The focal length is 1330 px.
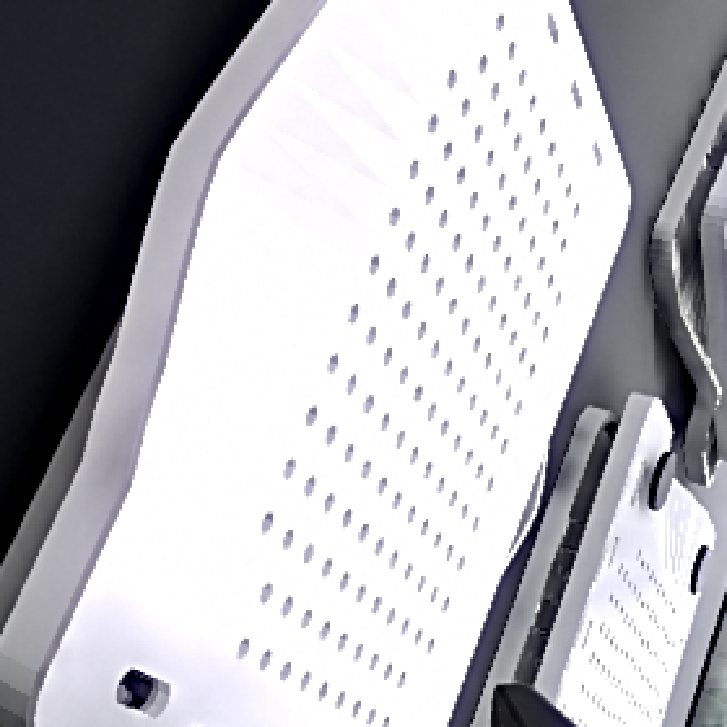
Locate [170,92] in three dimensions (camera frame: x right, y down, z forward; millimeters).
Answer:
(-18, -26, 123)

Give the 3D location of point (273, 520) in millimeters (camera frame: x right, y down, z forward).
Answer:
(-9, 15, 132)

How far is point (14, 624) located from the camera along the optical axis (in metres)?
0.11

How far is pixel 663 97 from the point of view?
0.26 meters

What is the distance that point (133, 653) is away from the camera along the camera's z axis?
4.52 inches

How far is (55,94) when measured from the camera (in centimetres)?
10.9

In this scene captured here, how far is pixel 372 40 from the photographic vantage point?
0.13 m

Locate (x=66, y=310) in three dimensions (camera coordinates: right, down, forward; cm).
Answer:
(-2.7, -0.5, 11.7)

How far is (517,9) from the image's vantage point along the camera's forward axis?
155mm

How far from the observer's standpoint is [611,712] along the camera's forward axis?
282 millimetres

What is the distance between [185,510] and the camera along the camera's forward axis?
11.7 cm

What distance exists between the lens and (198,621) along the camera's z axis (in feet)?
0.41
